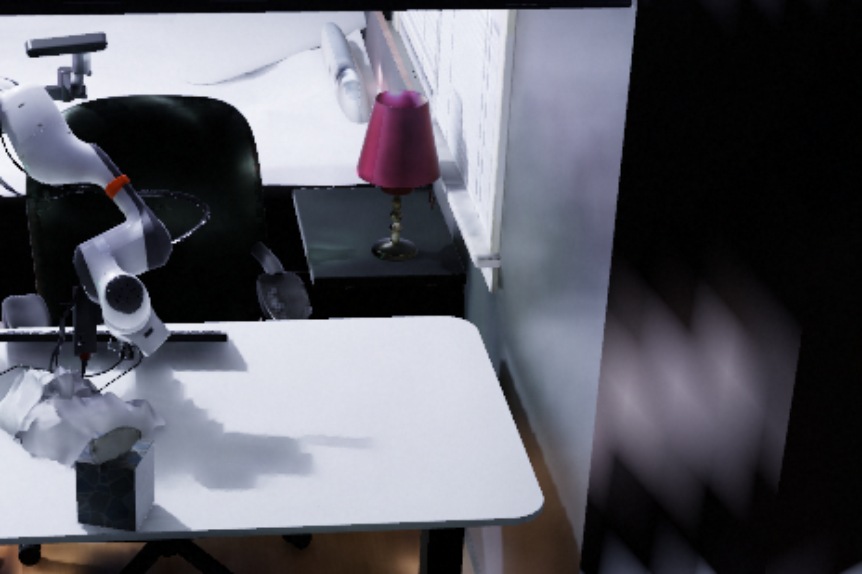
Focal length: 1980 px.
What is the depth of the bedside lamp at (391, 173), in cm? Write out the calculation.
Physical size ≈ 16.9 cm
Endpoints: (357, 164), (429, 183)
Apparent size = √((429 - 357)² + (183 - 164)²) = 74 px
Distance from the camera = focal length × physical size / apparent size = 1980 × 16.9 / 74 = 452.2 cm
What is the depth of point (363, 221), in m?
4.714
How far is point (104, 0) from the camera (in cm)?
290.2
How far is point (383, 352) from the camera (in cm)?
395.6
